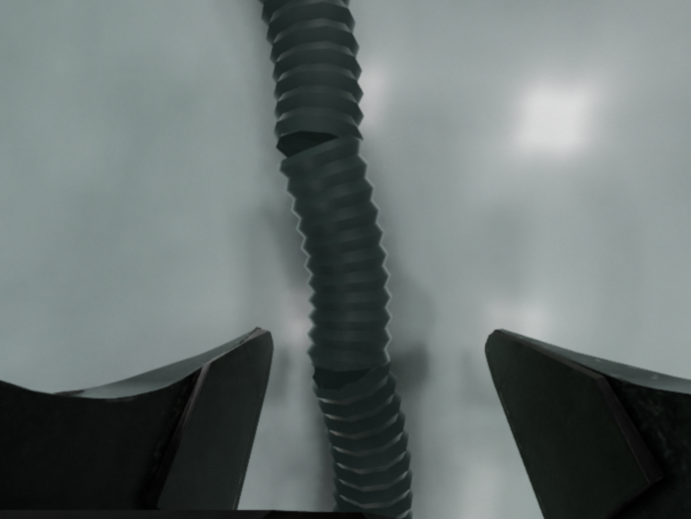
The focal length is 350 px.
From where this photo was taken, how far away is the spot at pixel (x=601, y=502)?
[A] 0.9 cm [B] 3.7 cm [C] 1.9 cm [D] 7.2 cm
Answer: [D] 7.2 cm
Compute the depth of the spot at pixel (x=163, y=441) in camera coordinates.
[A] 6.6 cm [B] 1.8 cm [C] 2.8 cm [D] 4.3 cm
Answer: [A] 6.6 cm
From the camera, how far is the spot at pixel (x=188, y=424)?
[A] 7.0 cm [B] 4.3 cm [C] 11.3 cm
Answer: [A] 7.0 cm
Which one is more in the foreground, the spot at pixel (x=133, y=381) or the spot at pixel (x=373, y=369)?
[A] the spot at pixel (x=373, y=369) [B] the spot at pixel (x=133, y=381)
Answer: [B] the spot at pixel (x=133, y=381)
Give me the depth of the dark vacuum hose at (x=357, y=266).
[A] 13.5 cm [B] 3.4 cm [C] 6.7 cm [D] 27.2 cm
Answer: [A] 13.5 cm
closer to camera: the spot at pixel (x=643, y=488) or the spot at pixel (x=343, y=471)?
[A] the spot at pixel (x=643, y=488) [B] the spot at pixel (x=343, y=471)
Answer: [A] the spot at pixel (x=643, y=488)
